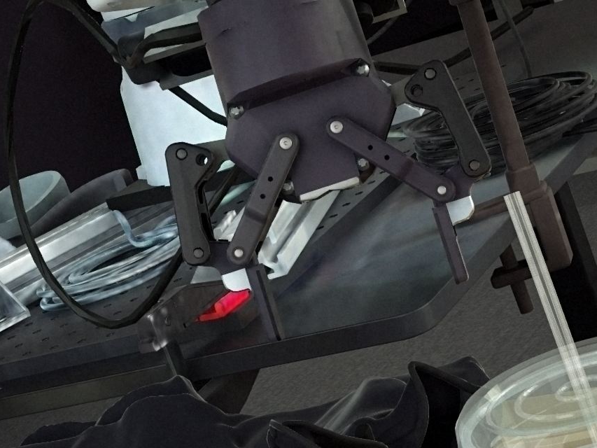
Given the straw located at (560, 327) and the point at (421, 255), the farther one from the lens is the point at (421, 255).
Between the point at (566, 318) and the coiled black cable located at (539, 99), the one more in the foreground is the coiled black cable located at (539, 99).
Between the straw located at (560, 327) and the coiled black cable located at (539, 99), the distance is 0.76 m.
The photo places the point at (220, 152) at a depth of 0.88 m.
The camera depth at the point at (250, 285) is 0.88 m.
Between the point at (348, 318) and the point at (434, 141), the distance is 0.30 m.
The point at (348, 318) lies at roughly 1.15 m from the camera.
